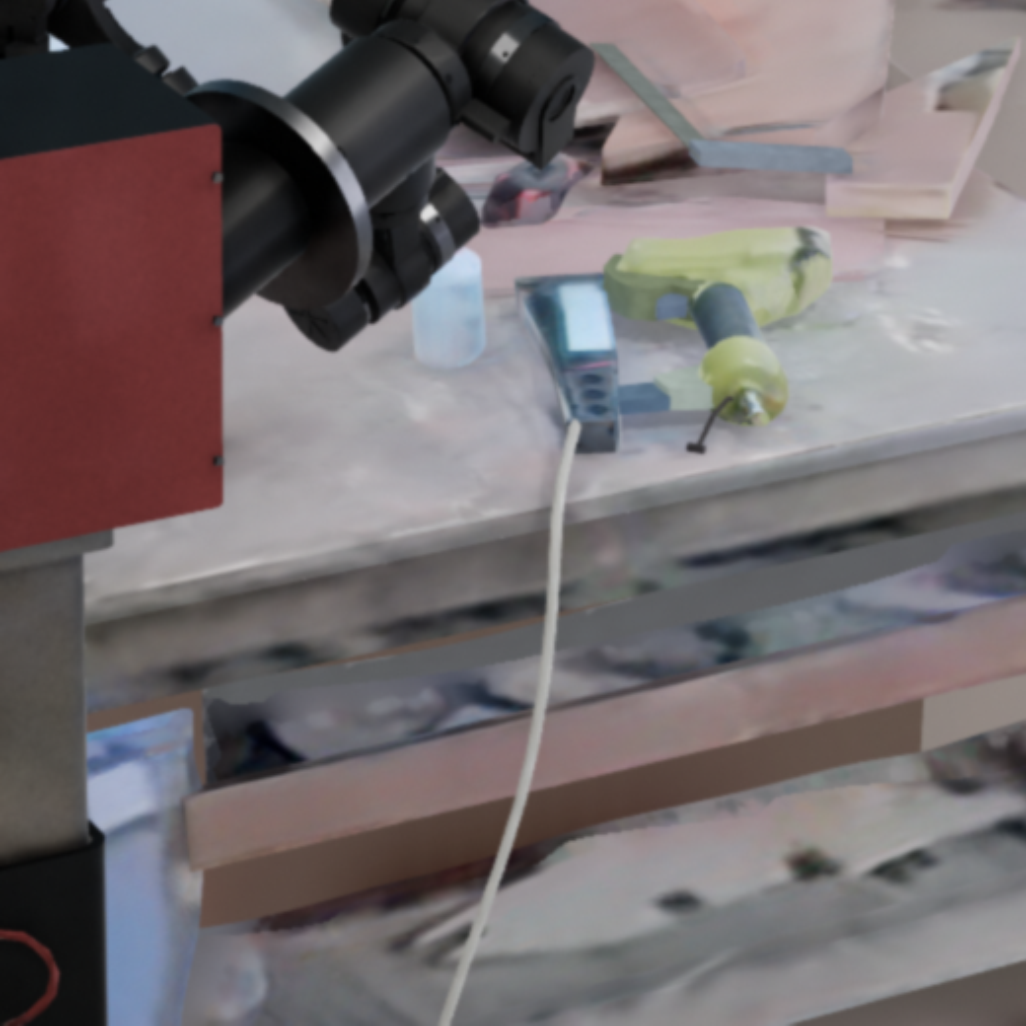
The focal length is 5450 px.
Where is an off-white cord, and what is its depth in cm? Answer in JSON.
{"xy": [545, 661], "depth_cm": 408.2}
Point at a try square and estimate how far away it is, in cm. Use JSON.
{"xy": [800, 162], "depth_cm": 462.4}
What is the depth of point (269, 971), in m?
4.298
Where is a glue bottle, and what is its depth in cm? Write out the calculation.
Location: (460, 320)
Opposite edges: (412, 313), (482, 308)
Size in pixels = sqrt((482 - 412)^2 + (313 - 308)^2) = 70 px
True size ≈ 5.6 cm
Distance = focal length * true size / size in pixels = 5450 * 5.6 / 70 = 436.0 cm
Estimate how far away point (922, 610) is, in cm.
444.7
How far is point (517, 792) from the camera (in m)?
4.120
